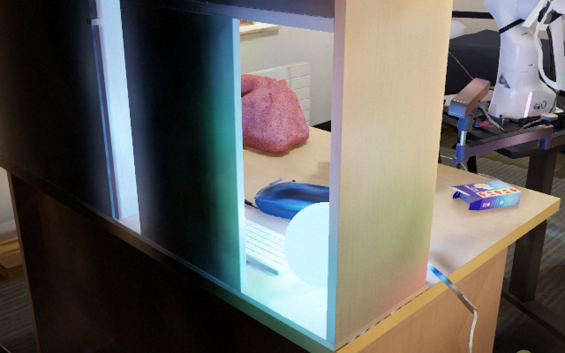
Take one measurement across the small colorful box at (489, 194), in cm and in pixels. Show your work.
Actual span ≈ 13.0 cm
Endpoints: (460, 198), (520, 191)
Apparent span = sqrt((520 - 460)^2 + (198 - 191)^2) = 60 px
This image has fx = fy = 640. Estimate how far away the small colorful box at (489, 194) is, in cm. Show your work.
Distance from the camera = focal length * actual span / apparent span = 640 * 13.0 / 60 = 138.7 cm
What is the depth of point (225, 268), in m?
1.097
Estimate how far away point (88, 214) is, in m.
1.431
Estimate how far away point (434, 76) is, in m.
0.947
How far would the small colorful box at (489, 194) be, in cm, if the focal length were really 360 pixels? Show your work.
Distance from the camera = focal length * actual span / apparent span = 360 * 13.0 / 60 = 78.0 cm
